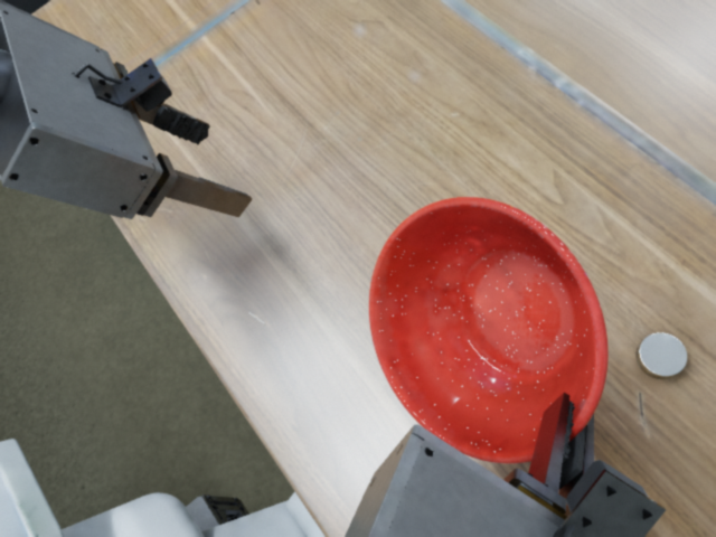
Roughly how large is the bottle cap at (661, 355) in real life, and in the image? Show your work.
True size ≈ 4.0 cm
Edge pixels: (644, 373), (678, 339)
Apparent size = √((678 - 644)² + (373 - 339)²) = 48 px
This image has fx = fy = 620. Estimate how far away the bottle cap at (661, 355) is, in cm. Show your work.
Depth = focal length · true size / apparent size = 620 · 4.0 / 48 = 51.7 cm
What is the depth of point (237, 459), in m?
1.457
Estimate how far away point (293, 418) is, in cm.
57.8
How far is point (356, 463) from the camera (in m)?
0.552
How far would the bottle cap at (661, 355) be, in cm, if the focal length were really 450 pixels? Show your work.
Depth = focal length · true size / apparent size = 450 · 4.0 / 48 = 37.5 cm
